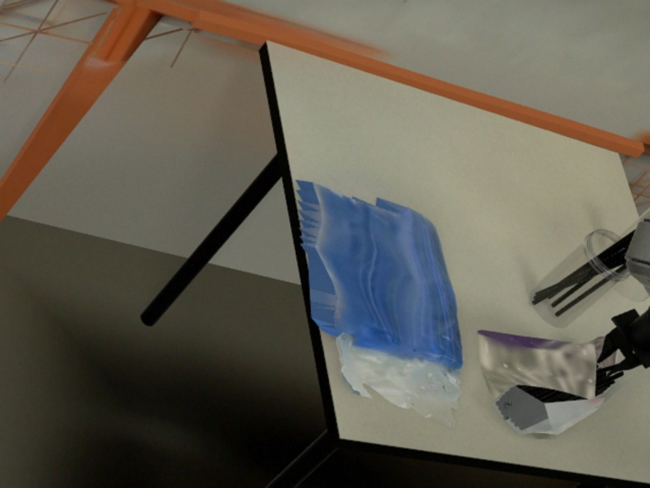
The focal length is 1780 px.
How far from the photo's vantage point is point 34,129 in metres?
3.37

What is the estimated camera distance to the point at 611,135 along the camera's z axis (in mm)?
3592

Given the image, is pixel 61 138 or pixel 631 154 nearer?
pixel 61 138

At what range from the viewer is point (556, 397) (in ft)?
9.86

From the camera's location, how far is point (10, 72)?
3221 millimetres

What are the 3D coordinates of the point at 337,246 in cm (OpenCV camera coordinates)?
(2.1, 0.4, 296.0)

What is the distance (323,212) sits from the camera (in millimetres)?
2986

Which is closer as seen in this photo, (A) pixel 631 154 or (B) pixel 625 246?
(B) pixel 625 246

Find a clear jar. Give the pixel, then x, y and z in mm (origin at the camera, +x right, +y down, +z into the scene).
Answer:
[582, 283], at (446, 68, 3087)

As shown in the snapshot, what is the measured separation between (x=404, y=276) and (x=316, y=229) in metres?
0.17

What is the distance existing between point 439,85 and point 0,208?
89.0 cm

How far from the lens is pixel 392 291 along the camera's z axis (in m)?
2.96

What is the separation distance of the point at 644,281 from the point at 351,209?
2.137 feet

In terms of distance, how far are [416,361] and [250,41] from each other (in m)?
0.69

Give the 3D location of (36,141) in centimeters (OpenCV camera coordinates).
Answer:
(-54.5, -19.3, 335.8)

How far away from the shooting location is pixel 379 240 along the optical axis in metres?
3.01

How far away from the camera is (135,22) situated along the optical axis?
3.14m

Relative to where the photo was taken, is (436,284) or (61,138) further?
(61,138)
